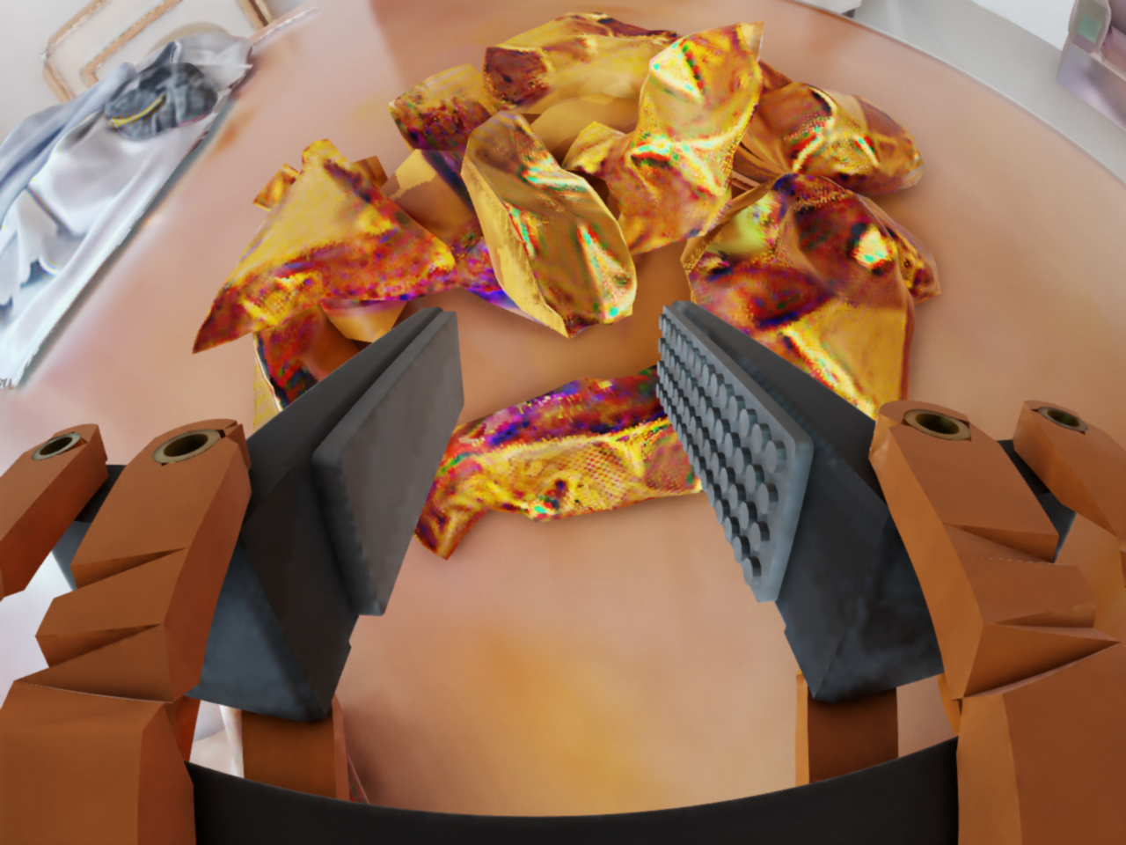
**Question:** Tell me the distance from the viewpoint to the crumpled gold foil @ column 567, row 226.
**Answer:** 13.6cm

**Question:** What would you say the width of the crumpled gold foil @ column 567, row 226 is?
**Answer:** 4.0cm

